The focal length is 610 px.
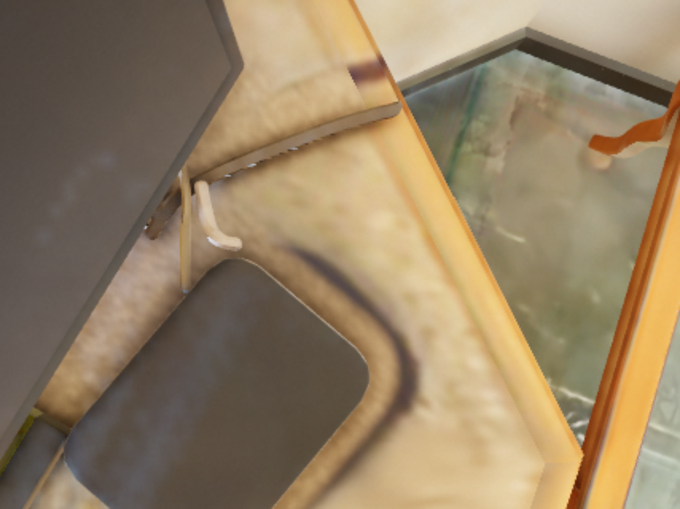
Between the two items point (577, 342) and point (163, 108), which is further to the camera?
point (577, 342)

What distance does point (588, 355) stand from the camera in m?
1.044

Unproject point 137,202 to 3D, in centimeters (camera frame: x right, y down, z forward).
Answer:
(-9.6, -2.4, 28.4)

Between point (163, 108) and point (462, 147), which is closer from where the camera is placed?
point (163, 108)

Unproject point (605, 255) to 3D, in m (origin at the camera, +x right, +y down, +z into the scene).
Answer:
(0.454, 0.001, 1.054)

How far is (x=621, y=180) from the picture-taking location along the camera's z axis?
1062 millimetres

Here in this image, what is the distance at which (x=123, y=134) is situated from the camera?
0.757ft

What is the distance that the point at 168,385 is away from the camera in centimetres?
31.8

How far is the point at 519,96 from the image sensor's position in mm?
1061

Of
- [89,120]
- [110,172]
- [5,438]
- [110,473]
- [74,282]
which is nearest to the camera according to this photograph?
[89,120]

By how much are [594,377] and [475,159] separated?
0.421 meters

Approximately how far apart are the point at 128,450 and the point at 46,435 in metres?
0.050

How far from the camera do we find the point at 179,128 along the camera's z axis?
0.281m

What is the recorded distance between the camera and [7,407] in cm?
27.2

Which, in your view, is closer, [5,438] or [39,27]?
[39,27]

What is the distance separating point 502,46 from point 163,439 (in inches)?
35.28

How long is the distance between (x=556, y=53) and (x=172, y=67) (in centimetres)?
93.5

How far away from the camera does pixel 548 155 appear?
3.472 feet

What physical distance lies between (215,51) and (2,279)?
0.440ft

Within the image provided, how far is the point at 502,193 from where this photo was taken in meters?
1.051

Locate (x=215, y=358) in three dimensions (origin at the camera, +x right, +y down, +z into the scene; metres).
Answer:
(-0.066, 0.055, 0.320)

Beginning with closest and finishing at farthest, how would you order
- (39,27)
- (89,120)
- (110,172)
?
(39,27)
(89,120)
(110,172)

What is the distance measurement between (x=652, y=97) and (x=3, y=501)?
1101mm
